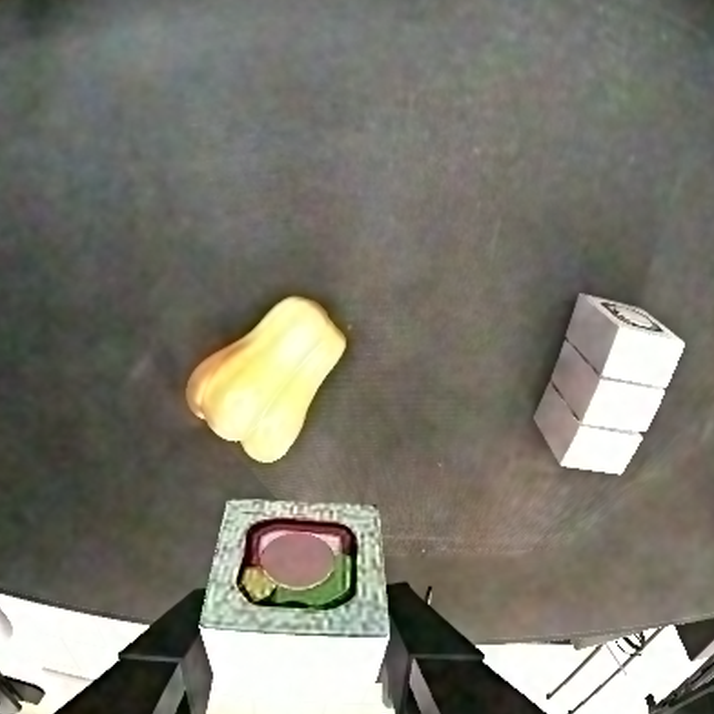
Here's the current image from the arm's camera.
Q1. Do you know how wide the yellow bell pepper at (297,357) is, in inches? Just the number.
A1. 1.4

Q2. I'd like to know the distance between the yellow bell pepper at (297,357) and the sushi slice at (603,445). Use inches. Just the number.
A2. 5.2

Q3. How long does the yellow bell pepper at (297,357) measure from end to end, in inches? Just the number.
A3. 2.2

